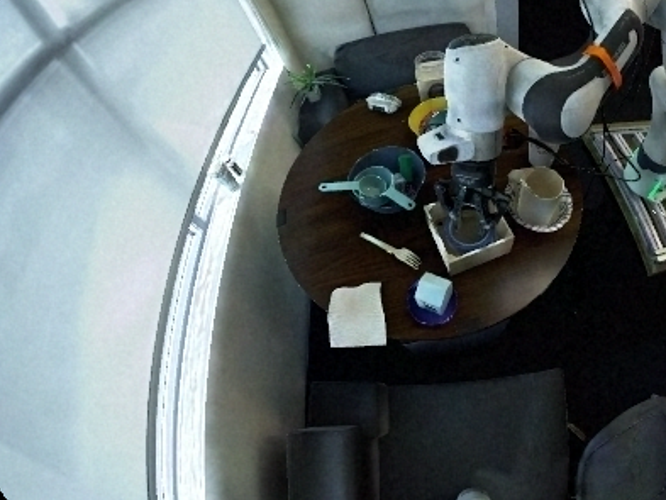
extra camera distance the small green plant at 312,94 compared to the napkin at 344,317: 118 centimetres.
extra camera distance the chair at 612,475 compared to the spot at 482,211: 8 centimetres.
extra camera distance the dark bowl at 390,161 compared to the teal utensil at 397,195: 10 centimetres.
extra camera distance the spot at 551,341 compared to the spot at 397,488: 26 centimetres.
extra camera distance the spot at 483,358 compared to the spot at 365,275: 68 centimetres.
